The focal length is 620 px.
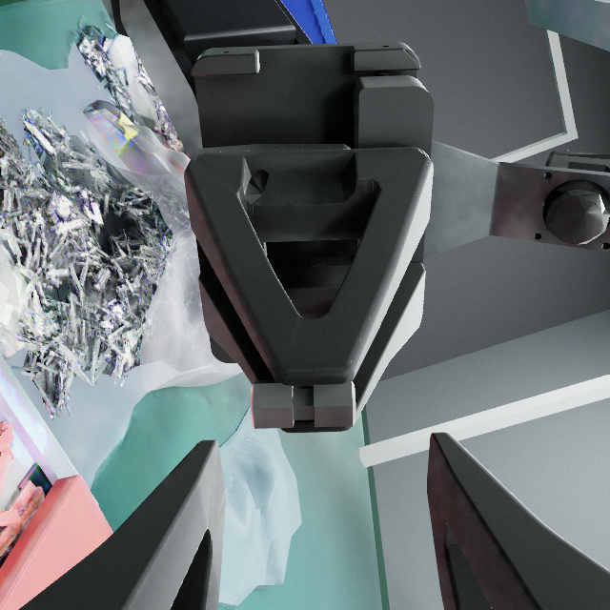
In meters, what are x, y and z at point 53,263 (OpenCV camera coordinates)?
(-0.176, -0.029, 0.433)

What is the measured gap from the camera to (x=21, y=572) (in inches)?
10.97

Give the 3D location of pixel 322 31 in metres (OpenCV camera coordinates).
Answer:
(0.046, -0.707, 1.600)

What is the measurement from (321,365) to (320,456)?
91.2 centimetres

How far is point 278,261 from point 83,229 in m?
0.323

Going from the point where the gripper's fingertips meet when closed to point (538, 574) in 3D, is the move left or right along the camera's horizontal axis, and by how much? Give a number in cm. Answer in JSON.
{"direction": "right", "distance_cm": 2.1}

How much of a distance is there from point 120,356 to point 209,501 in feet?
1.323

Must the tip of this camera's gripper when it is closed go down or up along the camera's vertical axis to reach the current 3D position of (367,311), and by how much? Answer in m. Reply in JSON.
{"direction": "up", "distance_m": 0.027}

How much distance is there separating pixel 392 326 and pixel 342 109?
0.072 metres

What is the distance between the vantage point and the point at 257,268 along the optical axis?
14.1 cm

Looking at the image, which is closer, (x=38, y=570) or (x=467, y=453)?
(x=467, y=453)

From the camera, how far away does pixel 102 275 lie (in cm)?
47.2

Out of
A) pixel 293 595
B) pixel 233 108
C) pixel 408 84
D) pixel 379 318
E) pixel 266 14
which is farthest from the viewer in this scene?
pixel 293 595

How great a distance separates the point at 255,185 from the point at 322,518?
2.631 feet

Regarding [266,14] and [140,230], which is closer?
[266,14]

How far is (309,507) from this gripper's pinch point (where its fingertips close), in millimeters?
782

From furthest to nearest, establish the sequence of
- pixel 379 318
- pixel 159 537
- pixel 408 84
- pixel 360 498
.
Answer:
pixel 360 498
pixel 408 84
pixel 379 318
pixel 159 537

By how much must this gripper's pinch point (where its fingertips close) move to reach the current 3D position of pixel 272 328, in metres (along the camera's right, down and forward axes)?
(-0.010, -0.023, 0.016)

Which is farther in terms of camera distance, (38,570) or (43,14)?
(43,14)

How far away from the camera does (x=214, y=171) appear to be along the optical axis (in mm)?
163

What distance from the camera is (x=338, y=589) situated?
0.855 metres

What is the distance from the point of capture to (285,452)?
0.831m

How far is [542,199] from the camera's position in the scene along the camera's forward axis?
20.0 cm

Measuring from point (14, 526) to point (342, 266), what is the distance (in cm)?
22.9

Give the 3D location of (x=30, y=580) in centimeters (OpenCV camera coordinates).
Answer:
(-12.5, 12.6, 28.2)

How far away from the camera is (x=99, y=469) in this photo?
1.398 ft

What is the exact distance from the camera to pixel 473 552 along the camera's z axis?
8.0cm
